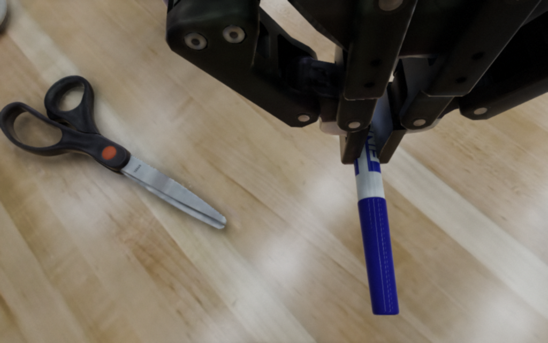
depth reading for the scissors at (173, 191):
24cm
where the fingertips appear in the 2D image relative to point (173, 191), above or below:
Above
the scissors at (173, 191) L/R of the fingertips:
Left
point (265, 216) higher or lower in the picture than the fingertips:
Lower
